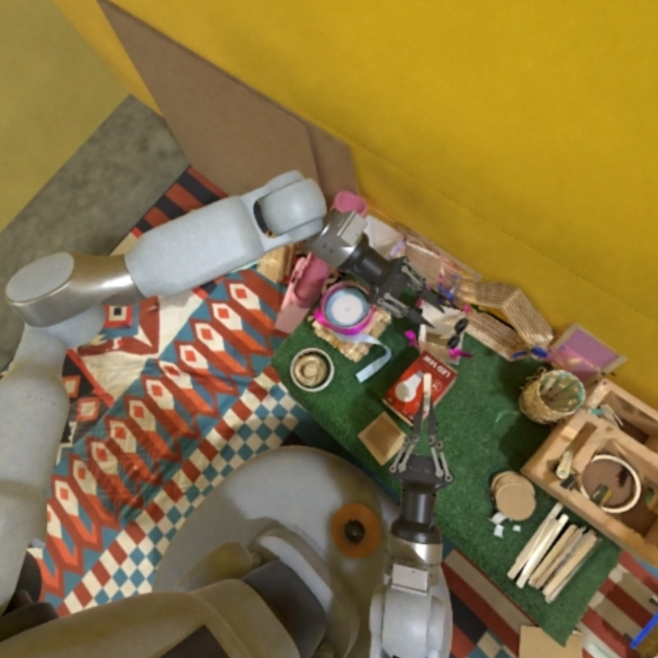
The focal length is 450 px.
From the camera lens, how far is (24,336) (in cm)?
58.9

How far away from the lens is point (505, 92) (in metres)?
0.418

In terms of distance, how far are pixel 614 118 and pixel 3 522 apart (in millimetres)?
636

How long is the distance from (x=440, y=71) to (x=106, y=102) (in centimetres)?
171.5

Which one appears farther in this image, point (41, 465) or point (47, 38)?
point (47, 38)

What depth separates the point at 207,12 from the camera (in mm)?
706

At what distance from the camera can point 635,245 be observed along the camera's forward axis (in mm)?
467

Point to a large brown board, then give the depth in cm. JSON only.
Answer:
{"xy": [255, 143], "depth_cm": 98.8}

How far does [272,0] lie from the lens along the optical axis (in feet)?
1.820

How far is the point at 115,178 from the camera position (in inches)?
65.12

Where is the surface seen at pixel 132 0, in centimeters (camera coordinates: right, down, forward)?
(-40.0, -66.8, 89.6)

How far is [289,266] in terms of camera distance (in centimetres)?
131.6

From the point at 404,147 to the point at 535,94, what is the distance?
0.799 ft

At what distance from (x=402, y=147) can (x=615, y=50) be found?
1.084 ft

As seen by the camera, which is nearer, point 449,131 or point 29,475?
point 29,475

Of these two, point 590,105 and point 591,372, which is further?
point 591,372

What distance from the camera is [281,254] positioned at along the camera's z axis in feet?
4.244

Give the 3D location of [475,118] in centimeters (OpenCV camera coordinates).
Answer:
(15.3, -22.1, 47.5)
